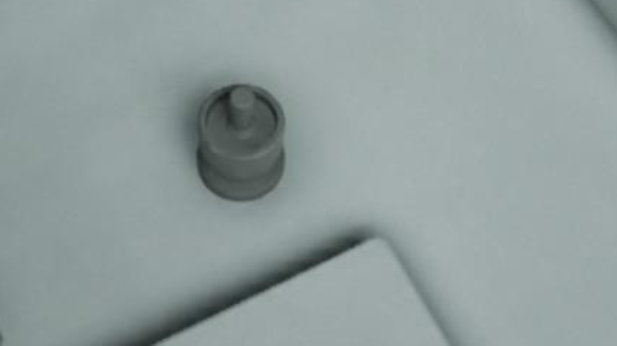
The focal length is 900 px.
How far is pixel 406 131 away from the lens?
0.516 feet

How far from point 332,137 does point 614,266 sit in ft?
0.172

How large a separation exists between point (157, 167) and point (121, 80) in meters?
0.018

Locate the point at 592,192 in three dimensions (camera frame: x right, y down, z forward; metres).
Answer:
(0.050, 0.003, 0.155)

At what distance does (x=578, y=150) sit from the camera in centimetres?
15.8

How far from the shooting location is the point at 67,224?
0.477 ft

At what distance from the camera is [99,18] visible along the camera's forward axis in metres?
0.163

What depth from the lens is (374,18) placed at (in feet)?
0.550

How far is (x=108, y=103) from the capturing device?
6.13 inches

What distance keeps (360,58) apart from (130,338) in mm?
64

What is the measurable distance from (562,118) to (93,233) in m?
0.084

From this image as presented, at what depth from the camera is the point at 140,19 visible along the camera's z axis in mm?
164

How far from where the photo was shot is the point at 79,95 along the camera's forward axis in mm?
156

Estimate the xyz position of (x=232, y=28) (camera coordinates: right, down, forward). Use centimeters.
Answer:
(-1.4, -2.6, 16.4)

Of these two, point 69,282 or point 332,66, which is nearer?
point 69,282

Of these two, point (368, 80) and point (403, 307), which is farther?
point (368, 80)
